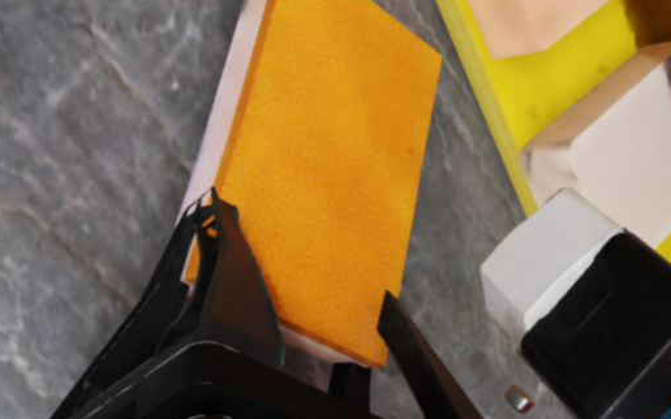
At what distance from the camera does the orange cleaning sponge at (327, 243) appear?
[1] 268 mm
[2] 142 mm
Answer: [1]
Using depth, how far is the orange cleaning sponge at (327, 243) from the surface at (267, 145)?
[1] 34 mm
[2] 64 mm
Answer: [1]
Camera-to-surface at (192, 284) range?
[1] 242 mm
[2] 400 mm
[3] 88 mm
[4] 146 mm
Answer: [1]
